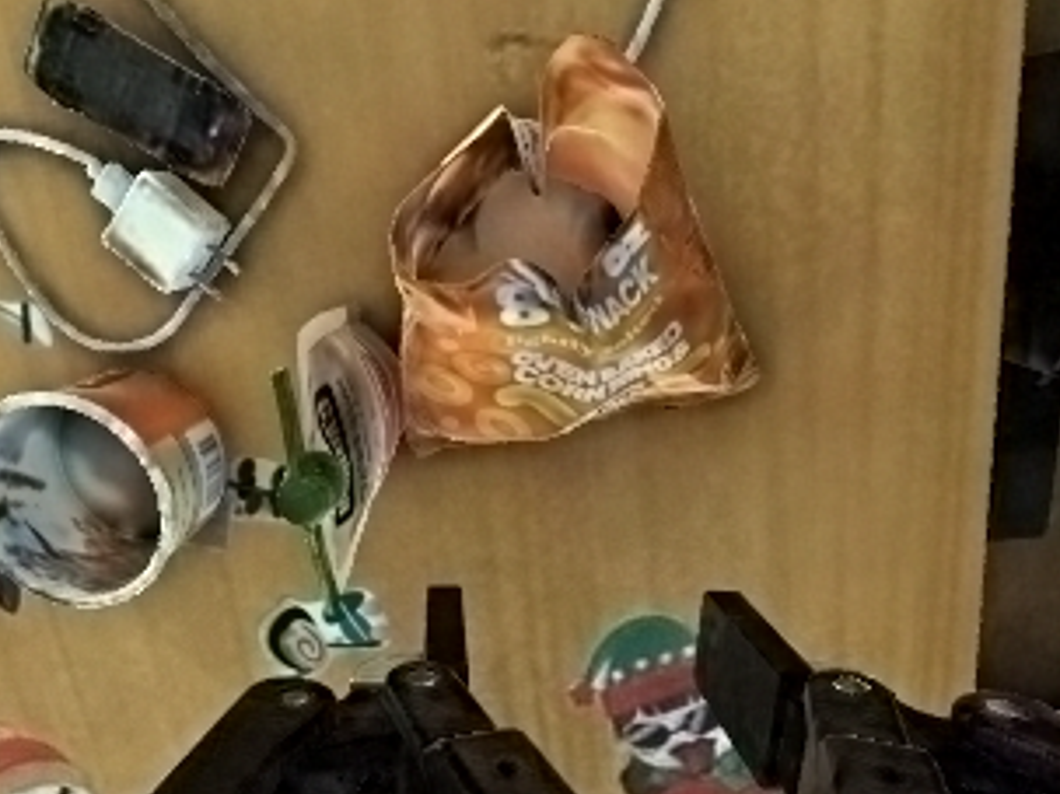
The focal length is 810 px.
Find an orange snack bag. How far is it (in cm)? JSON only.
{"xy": [613, 253], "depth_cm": 21.1}
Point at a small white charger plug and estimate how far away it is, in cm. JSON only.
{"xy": [162, 215], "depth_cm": 28.6}
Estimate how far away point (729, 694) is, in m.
0.148
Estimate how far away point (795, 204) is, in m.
0.274
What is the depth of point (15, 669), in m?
0.399
